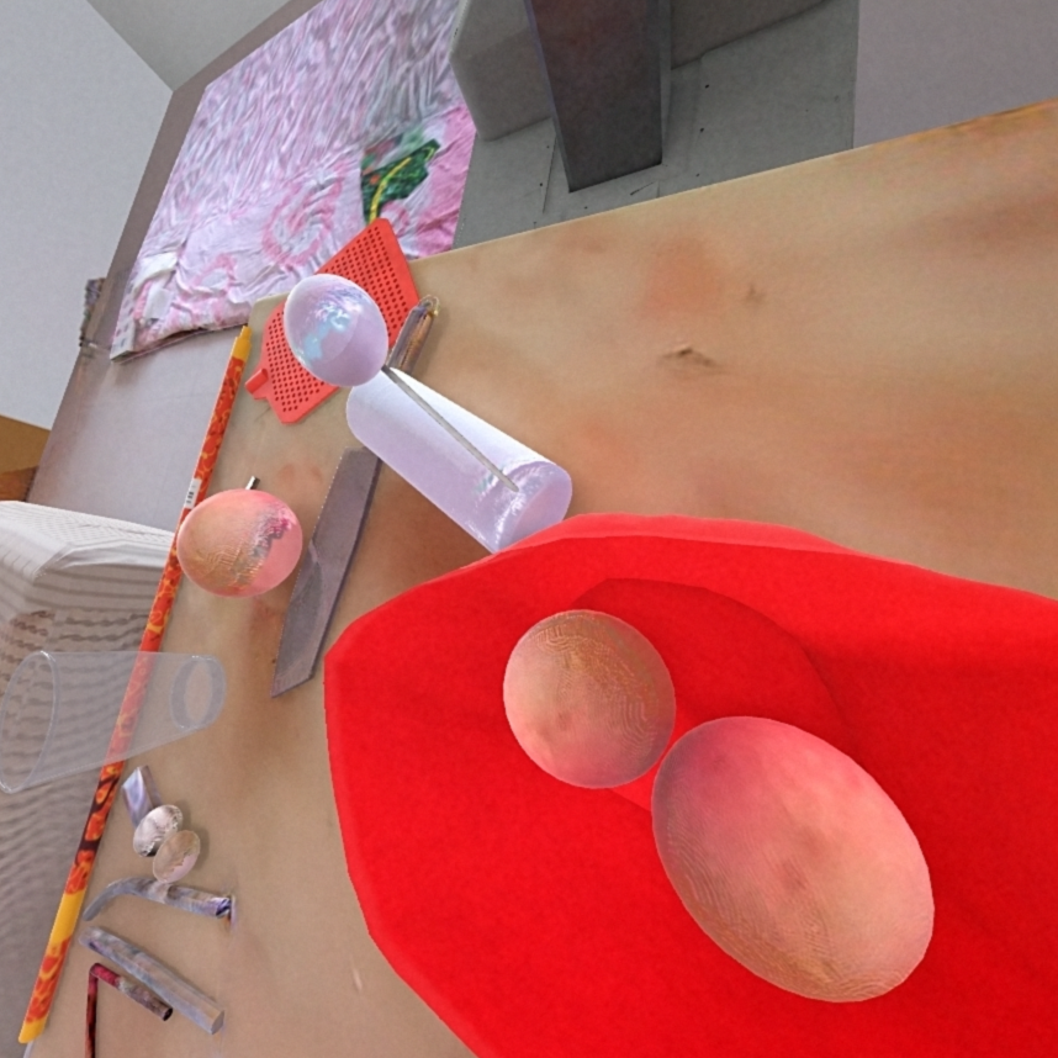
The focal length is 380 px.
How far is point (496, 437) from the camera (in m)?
0.185
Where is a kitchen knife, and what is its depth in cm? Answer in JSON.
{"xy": [347, 529], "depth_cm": 26.3}
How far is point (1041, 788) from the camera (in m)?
0.085
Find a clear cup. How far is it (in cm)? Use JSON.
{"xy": [57, 726], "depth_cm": 20.4}
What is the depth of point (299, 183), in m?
1.308
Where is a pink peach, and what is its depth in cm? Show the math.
Location: (236, 544)
Edges: (239, 489), (239, 597)
Size in the image = 597 - 489 = 108 px
Physical size ≈ 7.1 cm
Distance = focal length × physical size / size in the image = 380 × 7.1 / 108 = 25.0 cm
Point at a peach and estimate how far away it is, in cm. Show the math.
Location: (564, 687)
Edges: (504, 699), (675, 699)
Size in the image = 675 - 504 = 171 px
Physical size ≈ 6.1 cm
Distance = focal length × physical size / size in the image = 380 × 6.1 / 171 = 13.6 cm
